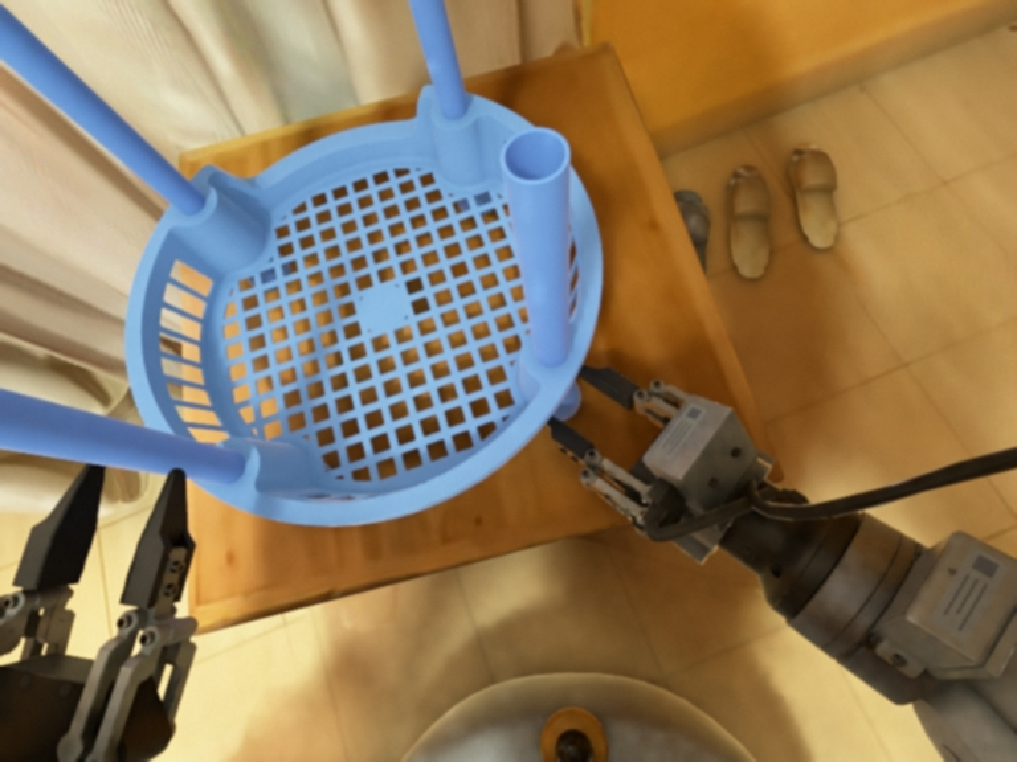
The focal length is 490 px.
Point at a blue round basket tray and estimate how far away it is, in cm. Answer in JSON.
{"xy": [221, 242], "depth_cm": 38.8}
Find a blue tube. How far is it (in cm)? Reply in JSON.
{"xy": [540, 163], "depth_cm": 16.3}
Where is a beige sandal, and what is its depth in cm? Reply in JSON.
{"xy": [803, 164], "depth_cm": 95.7}
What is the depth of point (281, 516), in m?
0.290
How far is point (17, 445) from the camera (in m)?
0.182
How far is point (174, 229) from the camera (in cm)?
37.1
